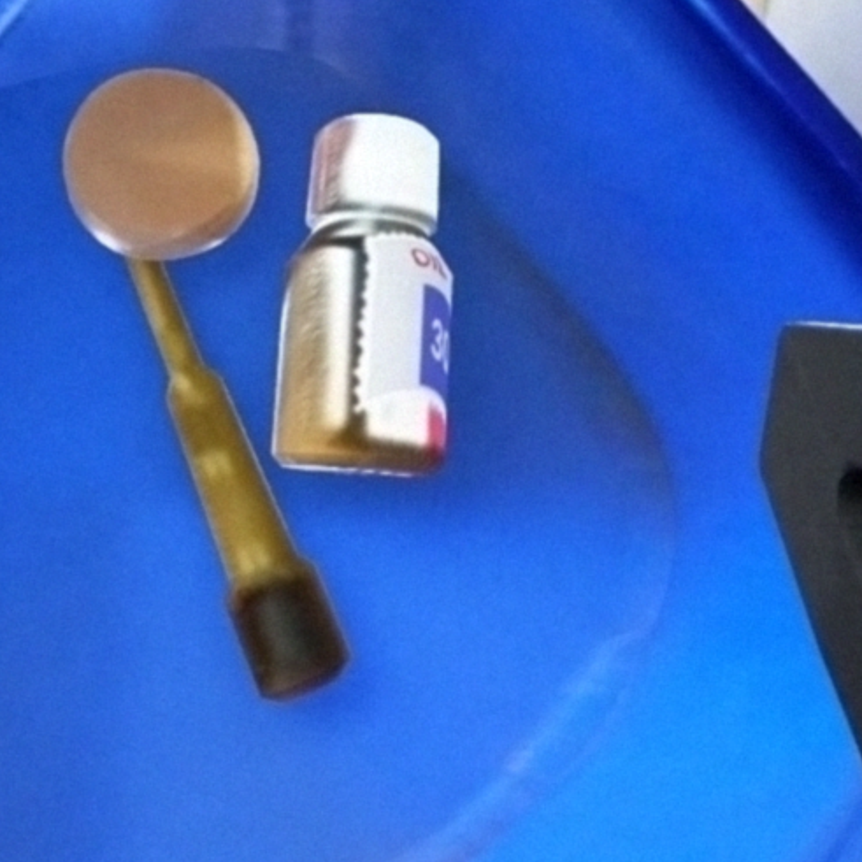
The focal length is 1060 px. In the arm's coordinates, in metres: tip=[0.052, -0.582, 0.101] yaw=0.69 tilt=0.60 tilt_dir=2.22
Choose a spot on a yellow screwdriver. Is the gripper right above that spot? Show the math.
Yellow screwdriver: pixel (272, 645)
Spot straight below the gripper: (332, 463)
Gap right in the picture ≈ -0.012 m
Gap up in the picture ≈ -0.033 m
Picture right, in the arm's axes = (cos(yaw), sin(yaw)) = (cos(0.69), sin(0.69)) = (0.771, 0.637)
Picture up, in the arm's axes = (-sin(yaw), cos(yaw)) = (-0.637, 0.771)
Move = gap right × picture right + gap up × picture up = -0.012 × (0.771, 0.637) + (-0.033) × (-0.637, 0.771) = (0.012, -0.033) m
New position = tip + move = (0.052, -0.582) + (0.012, -0.033) = (0.064, -0.615) m
Length of the move = √(0.012² + (-0.033)²) = 0.035 m
Lined up (within 0.02 m)? 0.035 ≥ 0.02, so no
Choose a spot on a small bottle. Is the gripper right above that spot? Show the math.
Small bottle: pixel (373, 341)
Spot straight below the gripper: (332, 463)
Gap right in the picture ≈ 0.007 m
Gap up in the picture ≈ 0.023 m
Picture right, in the arm's axes = (cos(yaw), sin(yaw)) = (cos(0.69), sin(0.69)) = (0.771, 0.637)
Picture up, in the arm's axes = (-sin(yaw), cos(yaw)) = (-0.637, 0.771)
Move = gap right × picture right + gap up × picture up = 0.007 × (0.771, 0.637) + 0.023 × (-0.637, 0.771) = (-0.009, 0.022) m
New position = tip + move = (0.052, -0.582) + (-0.009, 0.022) = (0.043, -0.560) m
Length of the move = √((-0.009)² + 0.022²) = 0.024 m
Lined up (within 0.02 m)? 0.024 ≥ 0.02, so no
